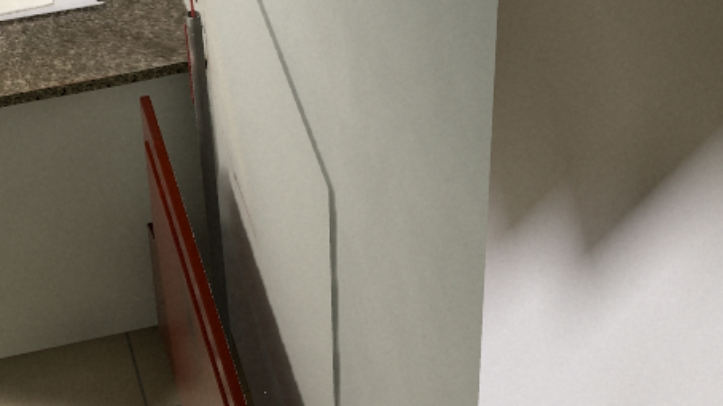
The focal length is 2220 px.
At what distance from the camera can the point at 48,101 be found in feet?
14.908

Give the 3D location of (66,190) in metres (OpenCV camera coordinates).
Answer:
(-0.630, -0.027, 4.733)

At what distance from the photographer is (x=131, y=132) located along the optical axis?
466.9 centimetres

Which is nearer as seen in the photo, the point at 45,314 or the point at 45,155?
the point at 45,155

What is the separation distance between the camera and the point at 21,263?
190.92 inches

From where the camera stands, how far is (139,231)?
4.881 metres

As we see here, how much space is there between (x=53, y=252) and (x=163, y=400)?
0.418 m

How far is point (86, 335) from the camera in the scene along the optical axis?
199.52 inches

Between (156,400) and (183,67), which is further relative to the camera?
(156,400)

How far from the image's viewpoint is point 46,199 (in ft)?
15.540

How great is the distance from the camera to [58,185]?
15.474ft

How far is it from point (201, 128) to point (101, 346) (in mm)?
717

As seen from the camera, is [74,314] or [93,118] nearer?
[93,118]

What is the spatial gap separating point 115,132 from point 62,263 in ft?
1.273

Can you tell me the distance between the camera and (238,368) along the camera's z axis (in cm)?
501.9

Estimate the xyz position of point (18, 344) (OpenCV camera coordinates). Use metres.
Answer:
(-0.779, 0.322, 5.027)

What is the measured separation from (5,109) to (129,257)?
551mm
